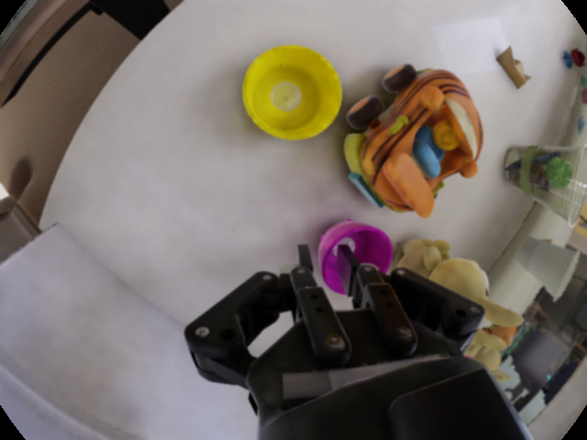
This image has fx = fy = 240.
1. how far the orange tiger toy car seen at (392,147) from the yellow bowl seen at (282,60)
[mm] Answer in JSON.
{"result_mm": 90}
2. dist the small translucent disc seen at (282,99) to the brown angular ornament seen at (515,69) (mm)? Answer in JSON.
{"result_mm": 289}
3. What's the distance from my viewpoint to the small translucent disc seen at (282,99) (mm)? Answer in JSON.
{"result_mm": 146}
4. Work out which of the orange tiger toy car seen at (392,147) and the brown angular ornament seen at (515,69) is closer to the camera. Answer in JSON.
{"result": "orange tiger toy car"}
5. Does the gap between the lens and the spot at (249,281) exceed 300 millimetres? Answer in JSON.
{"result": false}
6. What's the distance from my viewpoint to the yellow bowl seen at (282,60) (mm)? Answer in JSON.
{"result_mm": 133}
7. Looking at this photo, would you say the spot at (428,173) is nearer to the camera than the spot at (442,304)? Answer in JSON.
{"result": false}
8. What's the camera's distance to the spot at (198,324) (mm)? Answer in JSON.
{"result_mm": 81}
